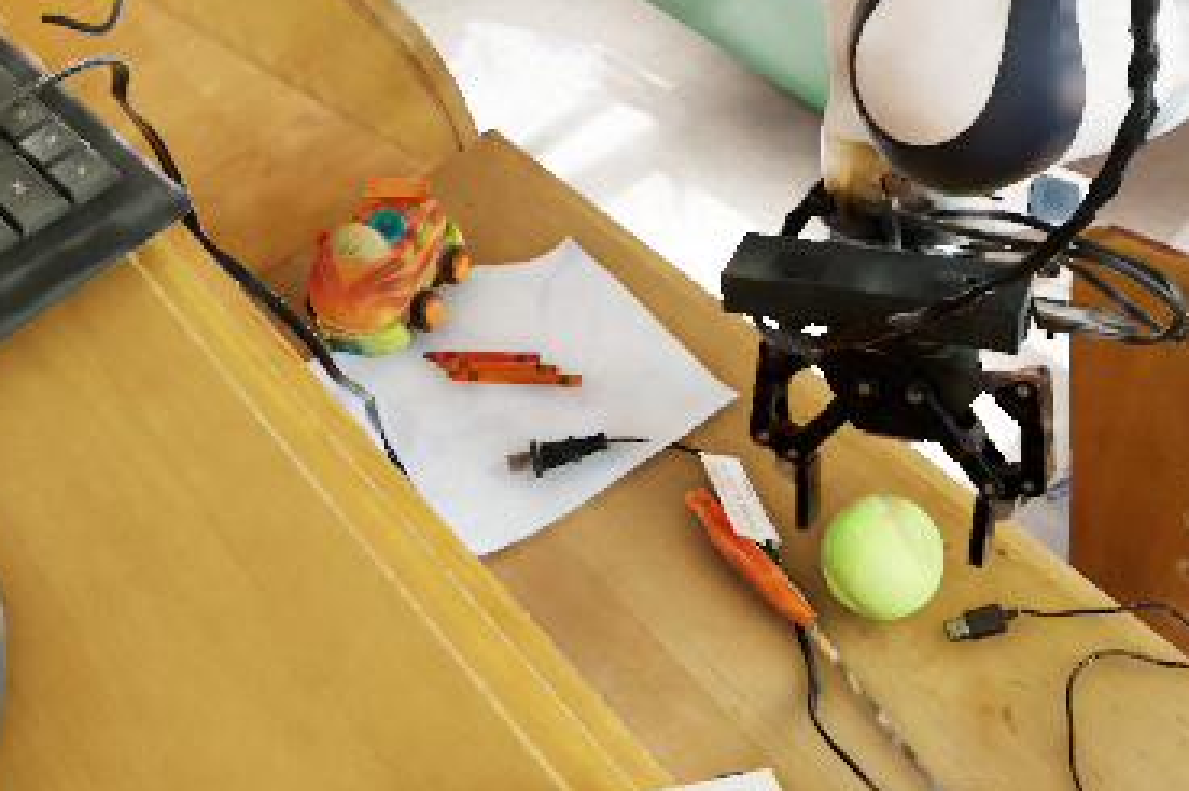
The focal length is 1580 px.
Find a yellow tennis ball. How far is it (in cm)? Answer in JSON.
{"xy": [886, 531], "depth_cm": 79.2}
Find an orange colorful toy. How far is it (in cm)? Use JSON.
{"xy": [415, 237], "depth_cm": 106.1}
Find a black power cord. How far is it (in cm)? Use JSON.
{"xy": [95, 59], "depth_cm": 56.1}
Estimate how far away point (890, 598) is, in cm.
79.1
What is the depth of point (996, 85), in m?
0.575
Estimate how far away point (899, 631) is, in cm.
82.1
